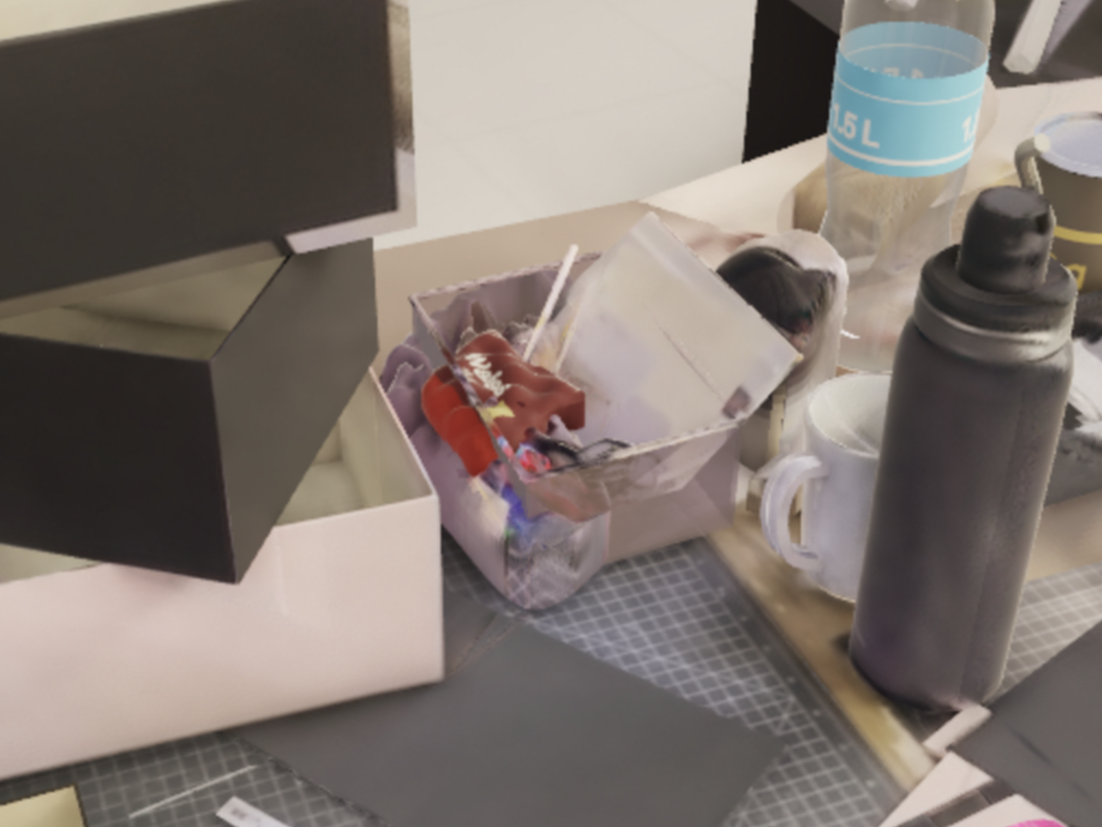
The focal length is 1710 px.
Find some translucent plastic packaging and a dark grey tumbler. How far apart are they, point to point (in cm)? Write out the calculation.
Translucent plastic packaging: at (629, 365), depth ≈ 99.5 cm
Dark grey tumbler: at (989, 415), depth ≈ 72.4 cm
Offset across the image ≈ 12.4 cm
Depth offset = 99.5 - 72.4 = 27.1 cm
Straight-line distance = sqrt(offset across the image^2 + depth offset^2) = sqrt(12.4^2 + 27.1^2) = 29.8 cm
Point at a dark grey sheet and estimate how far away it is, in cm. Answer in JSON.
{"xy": [609, 756], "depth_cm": 80.9}
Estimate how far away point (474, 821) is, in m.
0.778
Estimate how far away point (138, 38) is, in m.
0.667
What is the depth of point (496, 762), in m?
0.808
